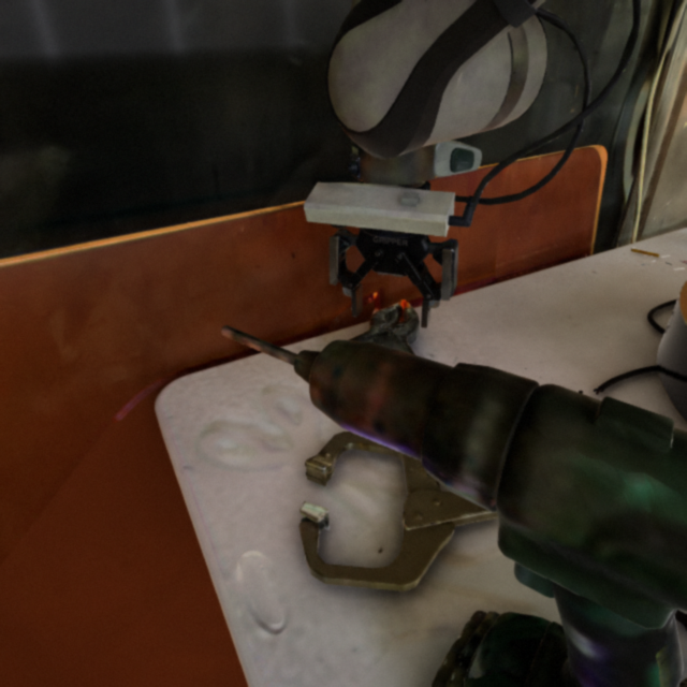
### At what distance from the camera does pixel <626, 56> appear? Reply in plain English.
Depth: 31.1 centimeters.

### Depth-wise, which is further back, pixel <617, 54> or pixel <347, 10>? Reply in plain English.
Pixel <617, 54> is farther.

### What is the Euclidean distance between pixel <626, 56> and pixel <38, 35>? Reply in plain English.
~46.2 centimeters

### How far into the scene is pixel <61, 528>, counting from the camera? Reply in plain English.
Pixel <61, 528> sits about 59.6 centimeters away.

### what is distance between pixel <89, 32> and pixel <61, 528>
Reply in plain English.
Just about 53.6 centimeters.

### So how far away from us is pixel <38, 35> in this picture? Reply in plain English.
Looks like 42.4 centimeters.

